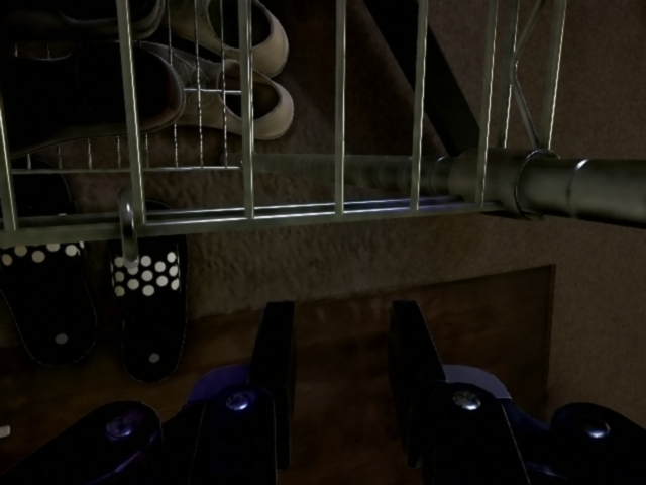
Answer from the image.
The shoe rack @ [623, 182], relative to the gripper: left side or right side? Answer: right
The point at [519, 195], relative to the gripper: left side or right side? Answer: right
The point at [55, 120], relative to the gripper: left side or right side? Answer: left
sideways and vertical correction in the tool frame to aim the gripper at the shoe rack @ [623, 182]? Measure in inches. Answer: right by 3.4 and up by 1.5
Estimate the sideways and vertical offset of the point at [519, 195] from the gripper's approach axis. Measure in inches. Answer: right by 2.8 and up by 1.0
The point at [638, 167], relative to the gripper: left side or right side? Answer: right
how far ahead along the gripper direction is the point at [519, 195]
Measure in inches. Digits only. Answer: 2.3
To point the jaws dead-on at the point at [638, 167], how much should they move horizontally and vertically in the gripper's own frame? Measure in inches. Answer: right by 3.5 and up by 1.7
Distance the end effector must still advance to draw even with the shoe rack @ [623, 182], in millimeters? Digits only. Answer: 24
